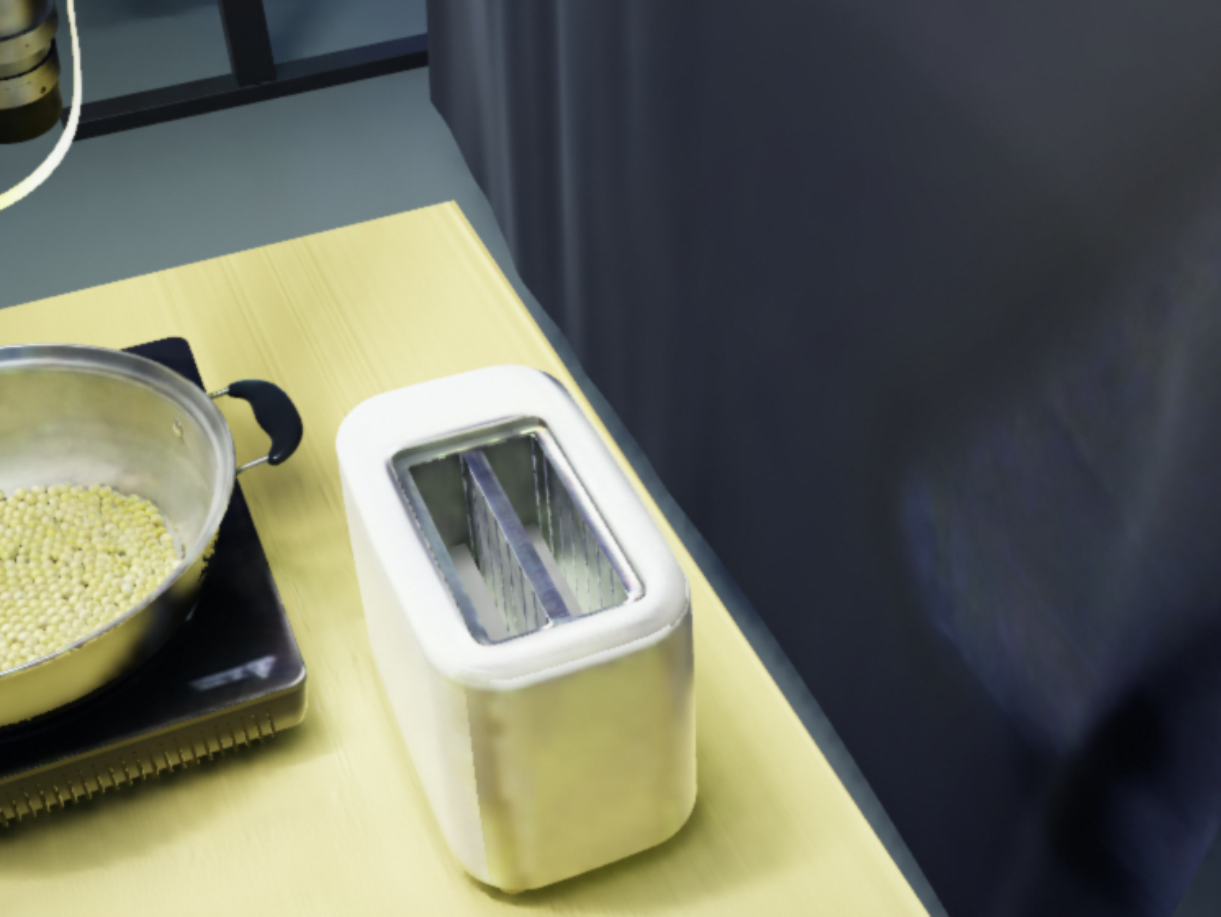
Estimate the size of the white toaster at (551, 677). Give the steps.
Physical size ≈ 27.1 cm
Edges: (451, 376), (612, 861)
Size in the image = sqrt((612 - 451)^2 + (861 - 376)^2) = 511 px
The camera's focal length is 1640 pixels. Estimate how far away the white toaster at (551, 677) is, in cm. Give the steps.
Distance = focal length * physical size / size in the image = 1640 * 27.1 / 511 = 87.0 cm
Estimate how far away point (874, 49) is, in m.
1.331
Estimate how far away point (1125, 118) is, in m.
1.050
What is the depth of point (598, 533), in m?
0.816
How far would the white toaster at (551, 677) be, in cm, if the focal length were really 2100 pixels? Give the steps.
Distance = focal length * physical size / size in the image = 2100 * 27.1 / 511 = 111.4 cm
